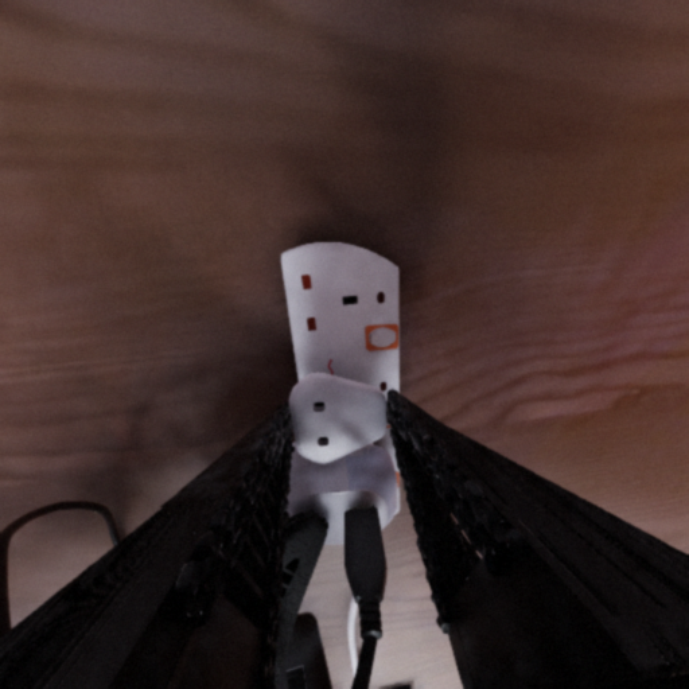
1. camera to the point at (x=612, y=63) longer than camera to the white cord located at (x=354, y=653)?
no
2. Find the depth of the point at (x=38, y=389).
approx. 131 mm
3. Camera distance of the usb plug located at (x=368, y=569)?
approx. 77 mm
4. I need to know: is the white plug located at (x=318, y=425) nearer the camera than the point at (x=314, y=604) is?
yes
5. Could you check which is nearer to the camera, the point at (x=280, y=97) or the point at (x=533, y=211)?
the point at (x=280, y=97)
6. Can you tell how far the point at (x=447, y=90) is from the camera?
approx. 110 mm
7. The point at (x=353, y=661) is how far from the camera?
approx. 223 mm
